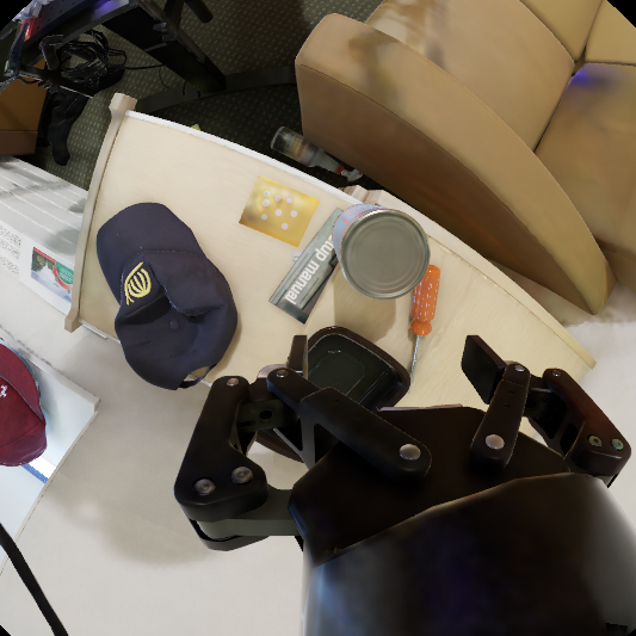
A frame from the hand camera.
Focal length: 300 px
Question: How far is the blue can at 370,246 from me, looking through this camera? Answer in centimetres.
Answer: approx. 22.7 cm

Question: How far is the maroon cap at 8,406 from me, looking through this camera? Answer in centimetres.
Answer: approx. 30.6 cm

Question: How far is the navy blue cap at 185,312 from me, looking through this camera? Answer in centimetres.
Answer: approx. 35.8 cm

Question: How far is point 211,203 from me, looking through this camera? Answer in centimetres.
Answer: approx. 34.6 cm

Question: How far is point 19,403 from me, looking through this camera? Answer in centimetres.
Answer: approx. 32.6 cm

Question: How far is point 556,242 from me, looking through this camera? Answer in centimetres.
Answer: approx. 36.5 cm

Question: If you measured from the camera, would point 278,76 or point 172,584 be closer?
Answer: point 172,584

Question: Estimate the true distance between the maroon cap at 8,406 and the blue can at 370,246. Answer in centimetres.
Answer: approx. 61.9 cm

